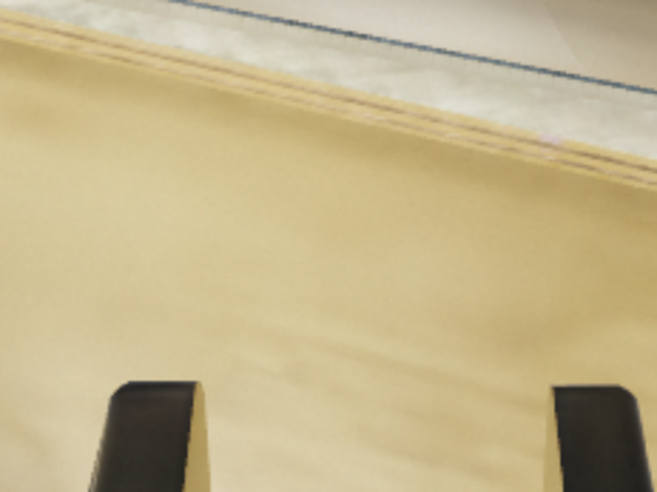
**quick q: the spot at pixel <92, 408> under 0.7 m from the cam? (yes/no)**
yes

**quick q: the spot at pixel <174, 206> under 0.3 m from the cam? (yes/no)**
no

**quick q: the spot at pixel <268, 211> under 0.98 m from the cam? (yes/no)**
yes

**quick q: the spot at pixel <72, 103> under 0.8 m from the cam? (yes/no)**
yes

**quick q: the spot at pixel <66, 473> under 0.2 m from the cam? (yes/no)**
no

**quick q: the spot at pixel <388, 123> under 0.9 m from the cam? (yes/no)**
yes

